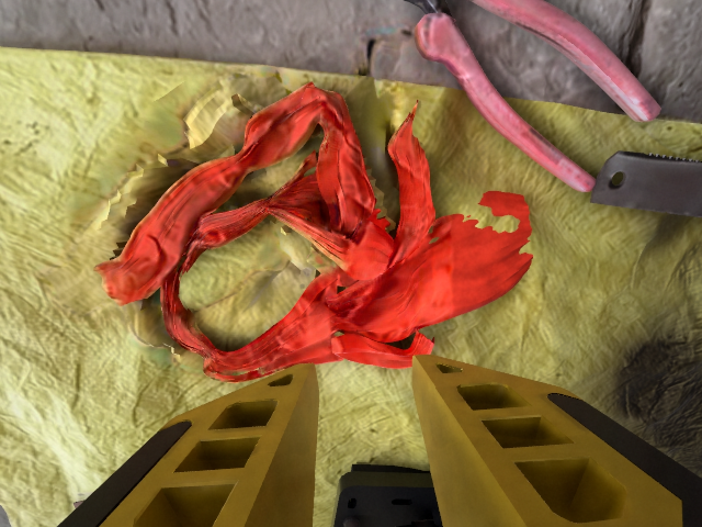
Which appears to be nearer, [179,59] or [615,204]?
[179,59]

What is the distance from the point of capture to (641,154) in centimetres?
17.5

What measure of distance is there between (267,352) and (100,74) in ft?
0.506

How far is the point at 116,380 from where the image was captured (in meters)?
0.187

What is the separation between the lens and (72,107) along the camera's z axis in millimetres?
142

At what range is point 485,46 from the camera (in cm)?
16.4

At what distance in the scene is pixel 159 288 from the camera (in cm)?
18.5

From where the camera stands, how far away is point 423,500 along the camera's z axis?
222 millimetres

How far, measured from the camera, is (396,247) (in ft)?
0.549

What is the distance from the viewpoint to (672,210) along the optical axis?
0.613 ft

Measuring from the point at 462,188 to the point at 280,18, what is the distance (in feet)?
0.413

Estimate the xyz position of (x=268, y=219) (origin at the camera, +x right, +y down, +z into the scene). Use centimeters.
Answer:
(-4.6, -2.5, 17.5)

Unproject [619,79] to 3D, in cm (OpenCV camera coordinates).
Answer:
(13.9, -9.5, 16.4)

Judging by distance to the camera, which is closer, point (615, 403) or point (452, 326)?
point (452, 326)

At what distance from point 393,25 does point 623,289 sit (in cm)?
21.1

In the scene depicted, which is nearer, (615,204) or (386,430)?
(615,204)
